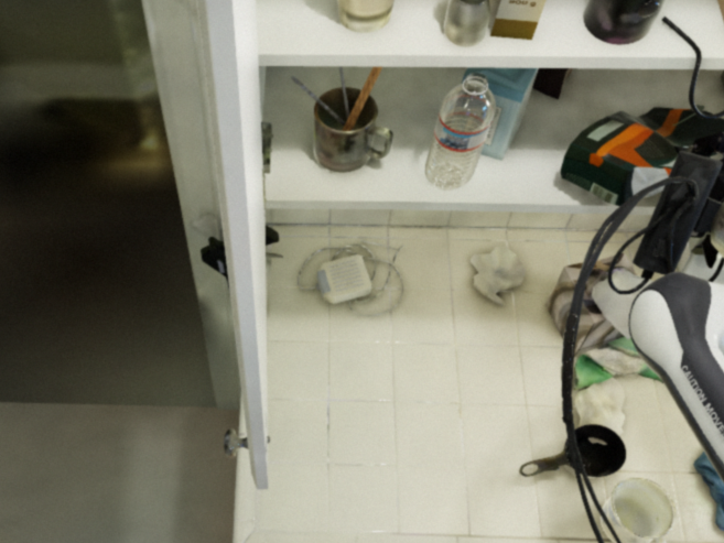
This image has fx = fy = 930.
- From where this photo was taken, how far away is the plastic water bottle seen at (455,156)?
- The depth is 3.7 feet.
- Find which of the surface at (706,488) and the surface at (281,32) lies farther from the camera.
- The surface at (706,488) is the farther one.
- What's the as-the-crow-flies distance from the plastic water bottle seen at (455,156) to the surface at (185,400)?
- My estimate is 5.2 feet.
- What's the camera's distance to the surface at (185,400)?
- 8.3 feet from the camera.
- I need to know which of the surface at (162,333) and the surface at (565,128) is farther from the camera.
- The farther one is the surface at (162,333).
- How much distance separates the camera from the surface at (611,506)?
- 4.6 feet or so.
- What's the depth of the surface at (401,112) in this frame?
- I'd estimate 4.2 feet.
